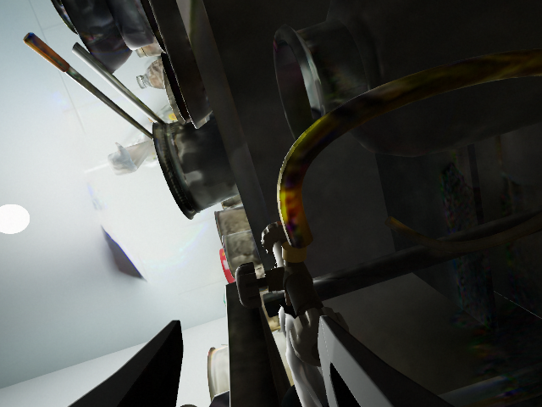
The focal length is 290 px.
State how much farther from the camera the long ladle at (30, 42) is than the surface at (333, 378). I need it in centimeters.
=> approx. 34.5 centimetres
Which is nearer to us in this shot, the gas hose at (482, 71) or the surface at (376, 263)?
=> the gas hose at (482, 71)
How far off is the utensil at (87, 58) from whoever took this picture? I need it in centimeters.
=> approx. 60.1 centimetres
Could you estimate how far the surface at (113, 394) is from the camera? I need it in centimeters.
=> approx. 5.8 centimetres
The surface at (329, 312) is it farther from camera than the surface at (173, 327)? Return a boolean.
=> true
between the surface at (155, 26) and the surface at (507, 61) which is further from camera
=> the surface at (155, 26)
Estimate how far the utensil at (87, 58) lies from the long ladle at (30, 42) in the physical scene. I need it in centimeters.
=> approx. 17.5 centimetres
